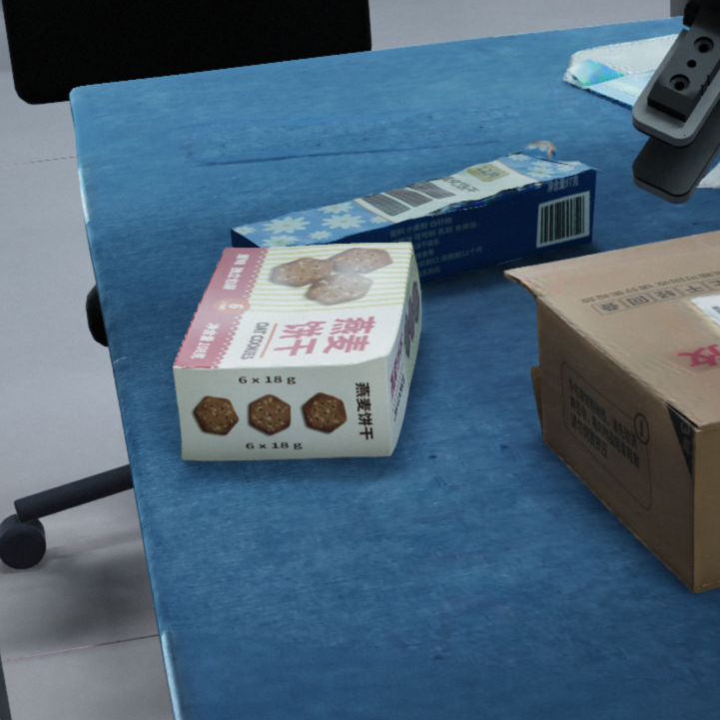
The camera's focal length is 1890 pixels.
direct distance the point at x=239, y=51–the point at x=300, y=303 (mm): 1206
depth of the cookie box @ x=276, y=356 (mm): 859
lens-to-point at x=300, y=303 distance (mm): 920
the point at x=705, y=262 z-depth (mm): 853
the point at x=211, y=426 observed depth (mm): 860
distance between the cookie box @ x=276, y=356 and the point at x=66, y=34 (mm): 1260
camera range to the point at x=66, y=34 (mm): 2037
depth of the point at x=83, y=69 (mm): 2055
